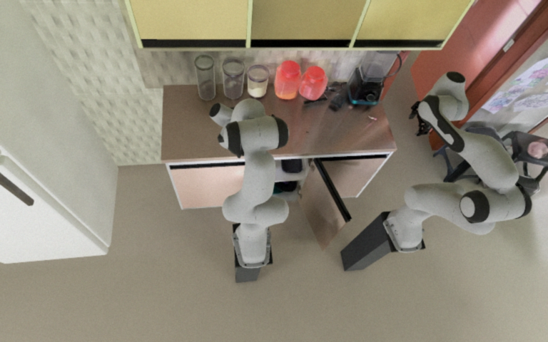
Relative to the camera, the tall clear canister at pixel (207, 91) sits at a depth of 1.85 m.
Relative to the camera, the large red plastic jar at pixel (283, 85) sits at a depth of 1.87 m.
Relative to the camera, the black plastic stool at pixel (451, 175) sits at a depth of 2.78 m.
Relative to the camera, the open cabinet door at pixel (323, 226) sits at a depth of 2.11 m.
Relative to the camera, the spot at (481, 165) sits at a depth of 1.11 m.
